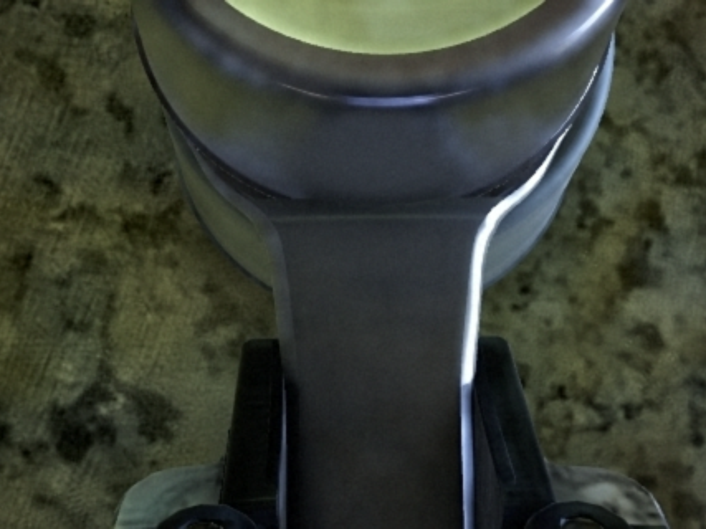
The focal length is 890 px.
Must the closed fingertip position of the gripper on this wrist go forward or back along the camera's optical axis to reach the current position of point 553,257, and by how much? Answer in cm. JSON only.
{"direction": "forward", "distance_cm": 5.4}

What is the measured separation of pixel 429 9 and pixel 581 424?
112mm

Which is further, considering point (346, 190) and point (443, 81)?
point (346, 190)

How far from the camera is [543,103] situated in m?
0.11

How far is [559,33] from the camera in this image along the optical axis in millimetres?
97

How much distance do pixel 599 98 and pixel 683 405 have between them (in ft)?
0.24

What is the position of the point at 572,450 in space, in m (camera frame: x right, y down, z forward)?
(0.045, 0.038, 0.183)

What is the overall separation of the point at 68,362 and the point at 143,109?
0.06m

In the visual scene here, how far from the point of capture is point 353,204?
124mm

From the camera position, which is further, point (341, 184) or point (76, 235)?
point (76, 235)

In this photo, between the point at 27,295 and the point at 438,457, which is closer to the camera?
the point at 438,457

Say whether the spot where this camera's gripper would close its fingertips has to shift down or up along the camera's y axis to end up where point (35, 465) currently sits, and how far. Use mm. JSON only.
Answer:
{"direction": "down", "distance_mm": 21}

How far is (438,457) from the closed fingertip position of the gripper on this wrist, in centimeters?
2.1

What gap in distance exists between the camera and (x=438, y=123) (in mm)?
101

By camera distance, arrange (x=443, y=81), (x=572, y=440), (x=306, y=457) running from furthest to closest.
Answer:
(x=572, y=440) > (x=306, y=457) > (x=443, y=81)

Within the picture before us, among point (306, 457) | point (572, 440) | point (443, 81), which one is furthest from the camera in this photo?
point (572, 440)

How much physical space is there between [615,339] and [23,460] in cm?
12.4

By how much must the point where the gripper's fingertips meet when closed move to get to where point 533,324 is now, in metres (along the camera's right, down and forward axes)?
(0.034, -0.007, 0.051)

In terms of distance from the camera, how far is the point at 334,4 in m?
0.10

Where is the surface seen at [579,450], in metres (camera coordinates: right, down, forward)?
(0.046, 0.038, 0.183)

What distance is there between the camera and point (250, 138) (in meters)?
0.11

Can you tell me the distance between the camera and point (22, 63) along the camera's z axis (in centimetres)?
19.4

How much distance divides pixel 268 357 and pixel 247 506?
2.9 cm

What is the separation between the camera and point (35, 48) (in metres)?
0.20

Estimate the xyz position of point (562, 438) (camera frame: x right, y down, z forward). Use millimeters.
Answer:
(43, 36, 183)

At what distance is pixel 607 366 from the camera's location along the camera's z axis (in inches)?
7.32

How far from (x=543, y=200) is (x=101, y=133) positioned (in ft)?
0.33
